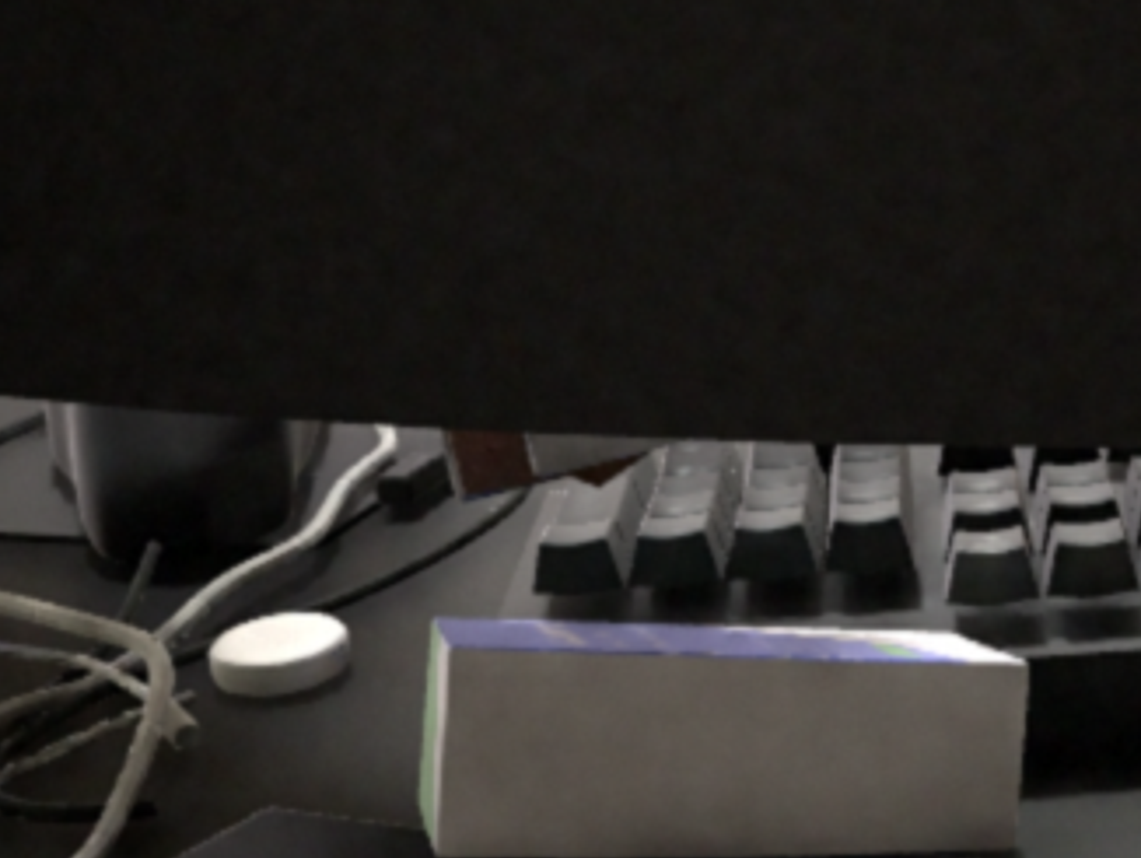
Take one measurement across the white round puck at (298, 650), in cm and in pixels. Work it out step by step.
Actual size ≈ 2.8 cm
Opposite edges: (210, 666), (349, 642)
Size in the image = √((349 − 210)² + (666 − 642)²) = 141 px
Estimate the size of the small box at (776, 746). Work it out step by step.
Actual size ≈ 9.9 cm
Opposite edges: (424, 736), (1021, 754)
Size in the image = √((1021 − 424)² + (754 − 736)²) = 597 px
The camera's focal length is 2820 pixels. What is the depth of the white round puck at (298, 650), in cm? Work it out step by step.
Depth = focal length × actual size ÷ size in the image = 2820 × 2.8 ÷ 141 = 56.0 cm
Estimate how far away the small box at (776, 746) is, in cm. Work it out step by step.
Depth = focal length × actual size ÷ size in the image = 2820 × 9.9 ÷ 597 = 46.8 cm
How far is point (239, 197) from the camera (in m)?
0.34
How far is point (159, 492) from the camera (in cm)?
64.2
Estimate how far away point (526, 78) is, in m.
0.33
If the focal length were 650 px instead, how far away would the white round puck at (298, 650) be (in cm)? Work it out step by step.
Depth = focal length × actual size ÷ size in the image = 650 × 2.8 ÷ 141 = 12.9 cm
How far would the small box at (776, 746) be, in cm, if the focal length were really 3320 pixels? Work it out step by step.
Depth = focal length × actual size ÷ size in the image = 3320 × 9.9 ÷ 597 = 55.1 cm
